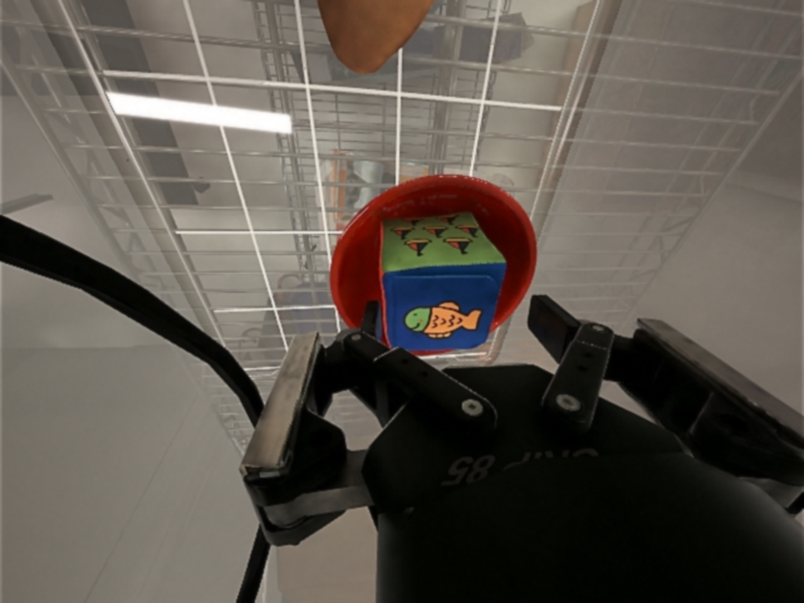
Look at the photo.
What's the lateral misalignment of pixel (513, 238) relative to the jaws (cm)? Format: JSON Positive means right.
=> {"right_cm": 5.8}
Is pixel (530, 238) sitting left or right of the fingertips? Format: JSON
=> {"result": "right"}
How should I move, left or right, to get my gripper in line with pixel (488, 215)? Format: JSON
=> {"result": "right"}
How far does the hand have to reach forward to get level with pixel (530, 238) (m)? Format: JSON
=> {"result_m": 0.044}
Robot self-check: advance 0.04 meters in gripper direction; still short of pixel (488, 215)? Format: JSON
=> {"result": true}
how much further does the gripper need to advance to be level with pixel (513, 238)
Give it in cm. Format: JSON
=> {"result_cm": 6.0}
